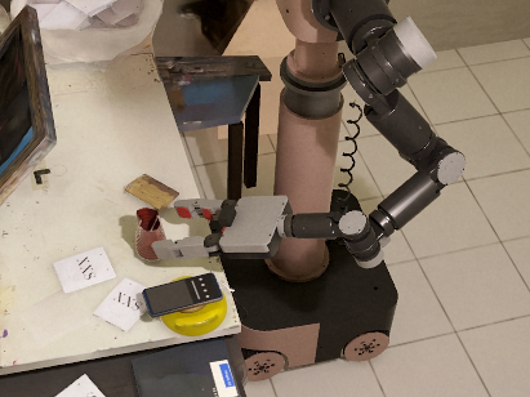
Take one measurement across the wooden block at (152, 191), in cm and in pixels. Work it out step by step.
Actual size: about 10.8 cm
Edges: (132, 180), (171, 202)
Size in the image = sqrt((171 - 132)^2 + (202 - 180)^2) = 45 px
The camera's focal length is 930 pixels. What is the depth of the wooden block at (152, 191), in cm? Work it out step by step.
Depth = focal length * actual size / size in the image = 930 * 10.8 / 45 = 223.2 cm
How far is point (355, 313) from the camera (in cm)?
259.0
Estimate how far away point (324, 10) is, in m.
1.855
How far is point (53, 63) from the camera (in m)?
2.452
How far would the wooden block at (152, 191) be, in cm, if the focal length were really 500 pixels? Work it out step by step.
Depth = focal length * actual size / size in the image = 500 * 10.8 / 45 = 120.0 cm
